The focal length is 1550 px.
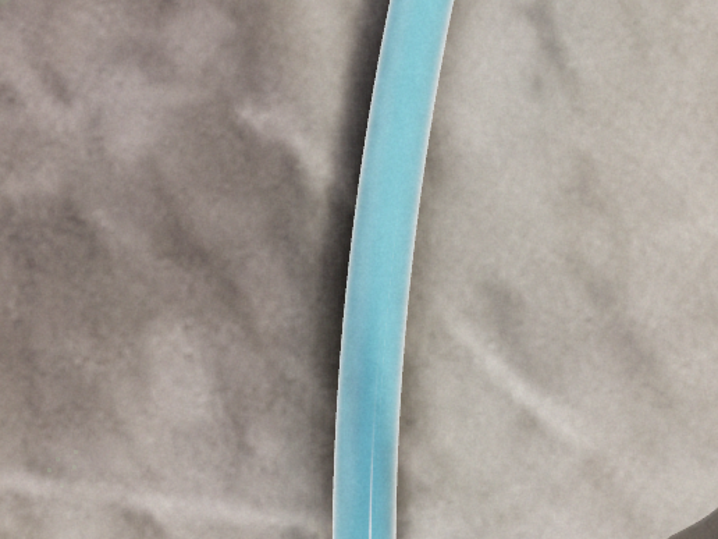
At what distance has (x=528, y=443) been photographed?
0.147m

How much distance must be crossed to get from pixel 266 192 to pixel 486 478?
0.035 meters

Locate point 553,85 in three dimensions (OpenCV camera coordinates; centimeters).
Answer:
(1.9, -1.8, 15.0)

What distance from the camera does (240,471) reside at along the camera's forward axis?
14.7 cm

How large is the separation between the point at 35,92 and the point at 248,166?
0.87 inches

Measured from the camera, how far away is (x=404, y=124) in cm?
13.9

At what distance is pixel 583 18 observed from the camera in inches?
5.94

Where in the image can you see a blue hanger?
(407, 82)

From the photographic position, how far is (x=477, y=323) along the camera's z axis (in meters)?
0.148

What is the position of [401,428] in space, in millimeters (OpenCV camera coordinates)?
(4, 15, 148)

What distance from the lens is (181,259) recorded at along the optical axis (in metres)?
0.149

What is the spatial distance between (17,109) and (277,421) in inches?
1.56

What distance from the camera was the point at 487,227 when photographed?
0.489 ft

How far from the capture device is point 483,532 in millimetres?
147
